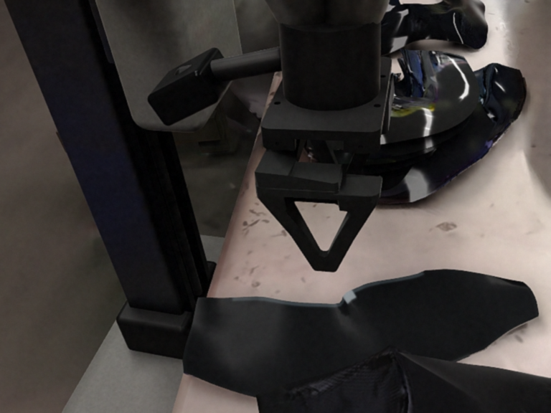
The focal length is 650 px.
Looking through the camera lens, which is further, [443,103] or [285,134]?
[443,103]

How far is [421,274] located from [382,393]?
168 mm

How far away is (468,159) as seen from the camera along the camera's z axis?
0.567 meters

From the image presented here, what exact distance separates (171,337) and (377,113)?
770 millimetres

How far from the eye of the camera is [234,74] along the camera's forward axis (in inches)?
15.01

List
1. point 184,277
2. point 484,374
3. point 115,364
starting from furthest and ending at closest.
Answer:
point 115,364 > point 184,277 > point 484,374

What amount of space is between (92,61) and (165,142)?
18.6 cm

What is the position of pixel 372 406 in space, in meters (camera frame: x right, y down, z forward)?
(0.049, 0.100, 0.322)

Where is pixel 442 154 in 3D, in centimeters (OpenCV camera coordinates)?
(15.0, -4.7, 58.1)

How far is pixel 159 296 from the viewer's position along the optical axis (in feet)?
3.362

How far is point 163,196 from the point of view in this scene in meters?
0.935

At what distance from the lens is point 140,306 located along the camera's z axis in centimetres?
105.9

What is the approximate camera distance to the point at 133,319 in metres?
1.051

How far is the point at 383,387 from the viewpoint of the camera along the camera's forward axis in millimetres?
332

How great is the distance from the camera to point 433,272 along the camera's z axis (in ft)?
1.580

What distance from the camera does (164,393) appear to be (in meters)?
1.035

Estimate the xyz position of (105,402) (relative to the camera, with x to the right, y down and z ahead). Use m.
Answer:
(-0.274, 0.315, 1.036)

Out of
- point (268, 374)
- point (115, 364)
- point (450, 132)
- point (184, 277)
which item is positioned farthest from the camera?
point (115, 364)

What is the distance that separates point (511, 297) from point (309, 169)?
202 millimetres

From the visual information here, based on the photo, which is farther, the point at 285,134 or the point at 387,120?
the point at 387,120

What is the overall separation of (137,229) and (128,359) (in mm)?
286

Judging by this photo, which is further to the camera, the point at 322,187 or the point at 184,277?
the point at 184,277

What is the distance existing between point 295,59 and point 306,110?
0.094 ft
